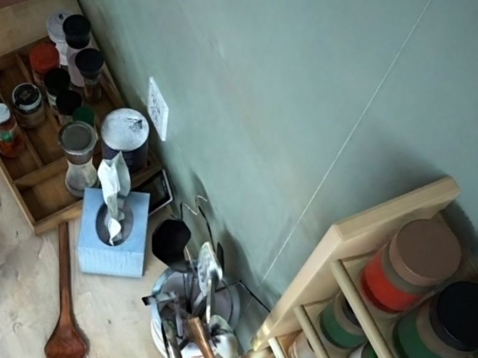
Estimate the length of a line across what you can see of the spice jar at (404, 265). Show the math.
Physical span ≈ 4.3 cm
Edges: (386, 243), (428, 293)
Span in the image = √((428 - 386)² + (293 - 243)²) = 65 px
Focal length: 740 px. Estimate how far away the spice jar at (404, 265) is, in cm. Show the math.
Distance from the camera = focal length × physical span / span in the image = 740 × 4.3 / 65 = 49.0 cm
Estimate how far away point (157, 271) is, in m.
1.361
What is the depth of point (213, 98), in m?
0.963
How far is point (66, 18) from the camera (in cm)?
136.4
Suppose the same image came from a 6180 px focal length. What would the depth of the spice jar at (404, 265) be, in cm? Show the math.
Distance from the camera = focal length × physical span / span in the image = 6180 × 4.3 / 65 = 408.8 cm
